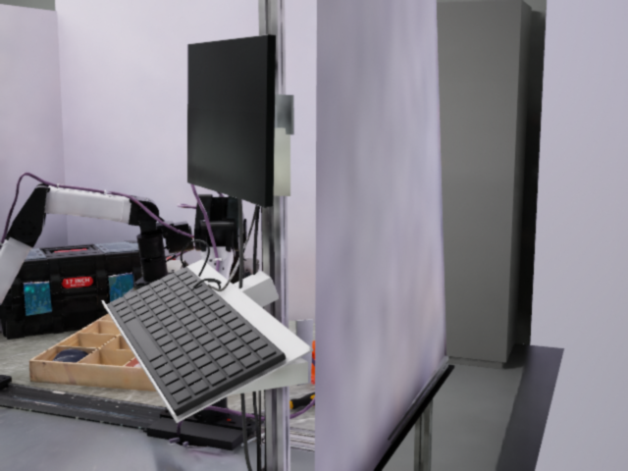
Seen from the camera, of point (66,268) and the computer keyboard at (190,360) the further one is point (66,268).
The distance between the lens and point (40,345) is 2.18 metres.
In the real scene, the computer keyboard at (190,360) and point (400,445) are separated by 2.47 metres, point to point.
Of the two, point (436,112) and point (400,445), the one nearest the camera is point (436,112).
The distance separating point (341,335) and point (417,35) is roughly 0.82 metres.
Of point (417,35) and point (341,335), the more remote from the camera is point (417,35).
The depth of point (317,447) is 1.31 metres.
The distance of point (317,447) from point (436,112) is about 1.10 metres.
